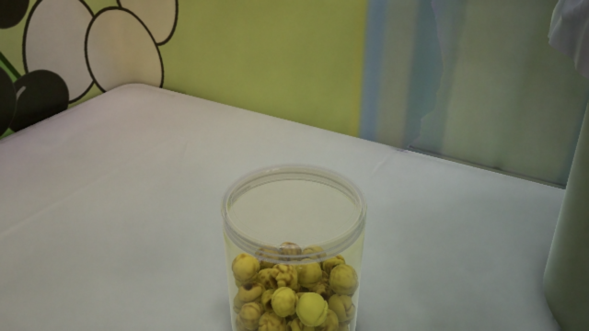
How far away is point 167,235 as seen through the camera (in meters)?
0.488

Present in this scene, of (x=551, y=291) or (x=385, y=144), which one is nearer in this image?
(x=551, y=291)

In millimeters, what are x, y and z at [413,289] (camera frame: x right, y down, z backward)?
(104, 108, -427)

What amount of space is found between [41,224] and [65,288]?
0.107 meters

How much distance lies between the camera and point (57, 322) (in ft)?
1.298

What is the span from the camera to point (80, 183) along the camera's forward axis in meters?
0.569

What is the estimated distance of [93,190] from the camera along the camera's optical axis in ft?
1.826

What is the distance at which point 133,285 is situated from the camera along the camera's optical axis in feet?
1.412

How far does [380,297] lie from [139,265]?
0.220 m

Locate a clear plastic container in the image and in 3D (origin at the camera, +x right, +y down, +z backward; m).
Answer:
[305,211], at (0.007, 0.030, -0.323)

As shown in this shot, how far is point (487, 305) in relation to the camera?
411 millimetres

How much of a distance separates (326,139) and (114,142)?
0.926 feet

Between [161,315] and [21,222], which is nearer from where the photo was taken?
[161,315]

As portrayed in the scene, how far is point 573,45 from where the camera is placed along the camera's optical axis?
32.2 cm

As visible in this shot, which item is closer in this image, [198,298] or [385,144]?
[198,298]

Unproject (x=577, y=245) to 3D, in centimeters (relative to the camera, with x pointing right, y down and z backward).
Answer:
(20.5, 5.8, -35.5)

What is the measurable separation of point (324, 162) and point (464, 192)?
168mm

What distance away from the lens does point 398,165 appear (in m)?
0.603
